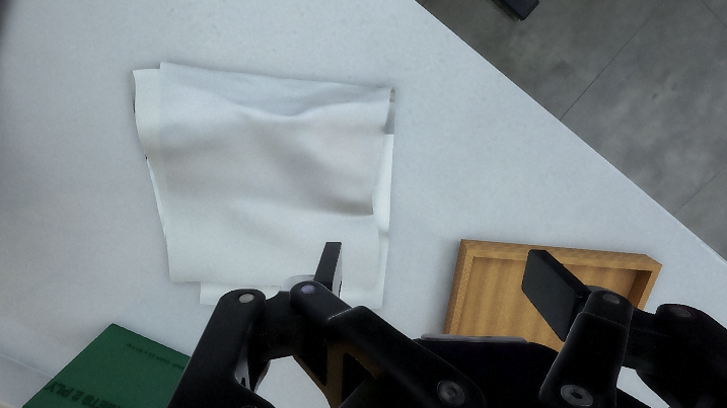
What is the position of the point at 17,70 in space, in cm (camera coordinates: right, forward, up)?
(-32.1, 33.2, 12.4)

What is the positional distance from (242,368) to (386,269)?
317 millimetres

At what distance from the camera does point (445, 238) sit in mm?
383

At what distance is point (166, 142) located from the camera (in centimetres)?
33.8

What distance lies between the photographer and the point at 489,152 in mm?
352

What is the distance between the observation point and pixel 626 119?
1168 mm

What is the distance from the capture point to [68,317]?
42.1cm

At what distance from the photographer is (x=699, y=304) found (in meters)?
0.407

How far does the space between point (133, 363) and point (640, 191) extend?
585 mm

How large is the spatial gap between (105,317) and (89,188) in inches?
6.41

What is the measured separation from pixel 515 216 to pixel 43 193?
0.501 m

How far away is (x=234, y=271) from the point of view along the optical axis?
390mm

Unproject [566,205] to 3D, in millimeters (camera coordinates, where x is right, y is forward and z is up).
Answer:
(217, 369, -2)

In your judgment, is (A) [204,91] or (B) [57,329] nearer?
(A) [204,91]

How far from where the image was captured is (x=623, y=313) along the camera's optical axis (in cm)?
10.4

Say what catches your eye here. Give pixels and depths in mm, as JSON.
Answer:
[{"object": "wooden tray wall", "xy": [518, 249], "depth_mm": 369}]

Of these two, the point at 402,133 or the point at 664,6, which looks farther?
the point at 664,6

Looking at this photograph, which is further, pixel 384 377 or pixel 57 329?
pixel 57 329
